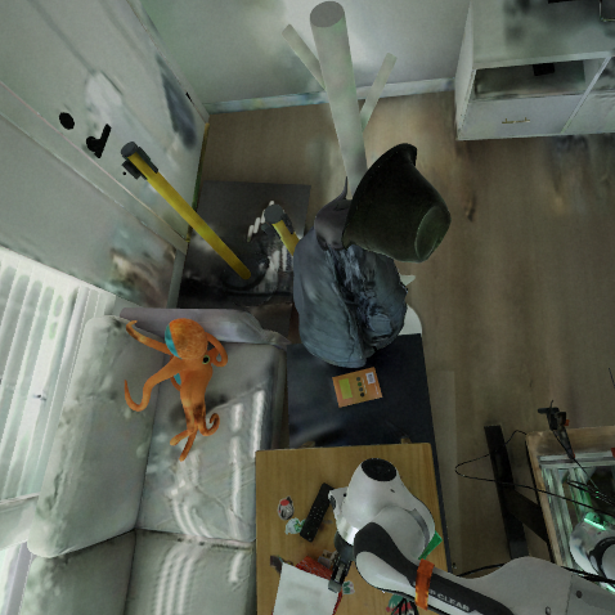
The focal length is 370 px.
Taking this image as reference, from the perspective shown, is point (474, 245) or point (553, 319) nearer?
point (553, 319)

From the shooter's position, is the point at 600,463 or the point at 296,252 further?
the point at 600,463

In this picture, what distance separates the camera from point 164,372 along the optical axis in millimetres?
1501

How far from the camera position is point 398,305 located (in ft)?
3.652

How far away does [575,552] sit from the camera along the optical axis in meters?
1.019

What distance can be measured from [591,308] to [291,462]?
174.7 cm

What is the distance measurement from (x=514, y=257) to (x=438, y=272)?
1.332ft

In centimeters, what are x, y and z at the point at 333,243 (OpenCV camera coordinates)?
(5.4, -12.8, 74.1)

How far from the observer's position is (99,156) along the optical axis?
1.675 m

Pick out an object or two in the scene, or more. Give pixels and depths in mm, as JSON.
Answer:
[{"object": "black hat", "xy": [403, 214], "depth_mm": 585}, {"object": "blue-grey coat", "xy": [335, 332], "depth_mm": 974}, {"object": "orange booklet", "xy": [360, 389], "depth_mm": 1592}, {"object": "yellow stand", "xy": [275, 221], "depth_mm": 1300}, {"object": "white coat hanger stand", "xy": [336, 37], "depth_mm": 419}, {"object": "white sheet", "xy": [300, 601], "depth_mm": 891}]

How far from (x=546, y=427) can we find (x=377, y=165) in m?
1.770

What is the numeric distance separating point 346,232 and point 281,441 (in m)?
1.596

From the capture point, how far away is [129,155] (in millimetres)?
1449

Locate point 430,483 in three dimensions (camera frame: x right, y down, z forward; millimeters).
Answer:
(329, 469, 977)

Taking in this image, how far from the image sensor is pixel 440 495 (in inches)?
56.22

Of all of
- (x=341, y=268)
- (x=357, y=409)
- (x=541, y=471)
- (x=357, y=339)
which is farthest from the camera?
(x=357, y=409)

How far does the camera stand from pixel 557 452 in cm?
115.6

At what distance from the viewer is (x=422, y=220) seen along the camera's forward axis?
603 mm
